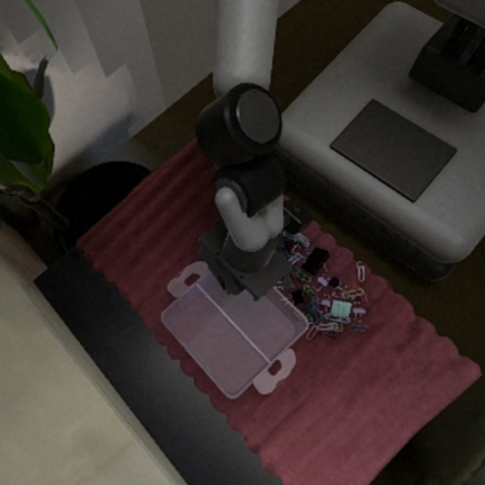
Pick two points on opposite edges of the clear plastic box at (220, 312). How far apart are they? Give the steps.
Physical size: about 19.4 cm
Opposite edges: (180, 272), (286, 377)
Size in the image = sqrt((286 - 180)^2 + (377 - 272)^2) = 149 px
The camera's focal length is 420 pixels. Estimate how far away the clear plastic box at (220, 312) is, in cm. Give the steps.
Depth = focal length * physical size / size in the image = 420 * 19.4 / 149 = 54.7 cm
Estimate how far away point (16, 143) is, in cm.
28.4
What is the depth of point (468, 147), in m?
0.832
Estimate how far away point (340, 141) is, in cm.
85.6
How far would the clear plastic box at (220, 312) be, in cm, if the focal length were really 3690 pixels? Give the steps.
Depth = focal length * physical size / size in the image = 3690 * 19.4 / 149 = 480.4 cm
